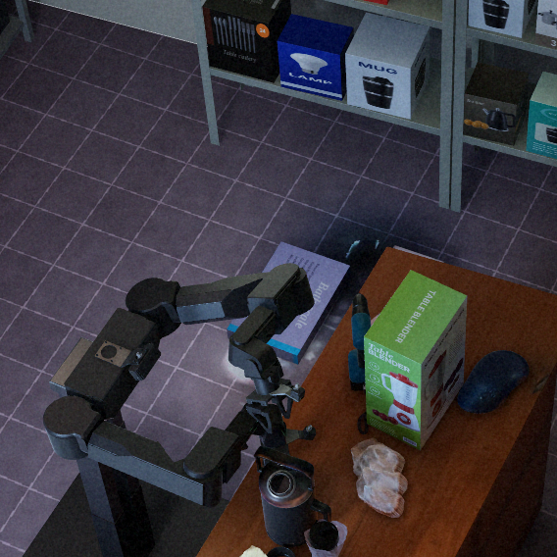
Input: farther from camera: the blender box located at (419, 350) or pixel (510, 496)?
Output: pixel (510, 496)
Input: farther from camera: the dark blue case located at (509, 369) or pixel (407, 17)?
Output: pixel (407, 17)
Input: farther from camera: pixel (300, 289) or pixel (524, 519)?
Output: pixel (524, 519)
